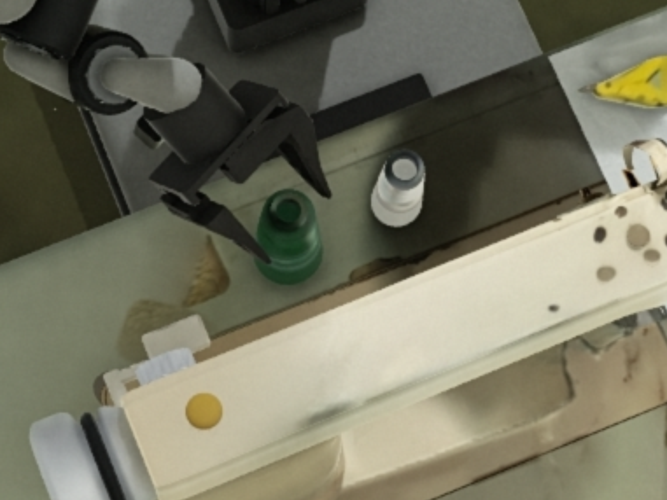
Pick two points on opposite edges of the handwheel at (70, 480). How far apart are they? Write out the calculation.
Actual size ≈ 3.6 cm
Edges: (47, 489), (97, 470)
Size in the image = √((97 − 47)² + (489 − 470)²) = 53 px
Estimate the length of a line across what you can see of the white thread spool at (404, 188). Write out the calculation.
Actual size ≈ 3.8 cm
Edges: (375, 185), (423, 191)
Size in the image = √((423 − 375)² + (191 − 185)²) = 48 px
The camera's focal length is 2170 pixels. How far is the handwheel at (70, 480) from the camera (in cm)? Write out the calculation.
Depth = focal length × actual size ÷ size in the image = 2170 × 3.6 ÷ 53 = 147.4 cm
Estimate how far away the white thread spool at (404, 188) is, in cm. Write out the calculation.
Depth = focal length × actual size ÷ size in the image = 2170 × 3.8 ÷ 48 = 171.8 cm
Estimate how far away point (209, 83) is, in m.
1.51
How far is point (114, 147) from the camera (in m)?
2.28
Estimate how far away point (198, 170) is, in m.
1.52
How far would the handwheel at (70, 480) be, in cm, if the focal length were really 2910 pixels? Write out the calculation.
Depth = focal length × actual size ÷ size in the image = 2910 × 3.6 ÷ 53 = 197.7 cm
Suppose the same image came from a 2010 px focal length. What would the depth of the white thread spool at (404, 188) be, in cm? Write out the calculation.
Depth = focal length × actual size ÷ size in the image = 2010 × 3.8 ÷ 48 = 159.1 cm
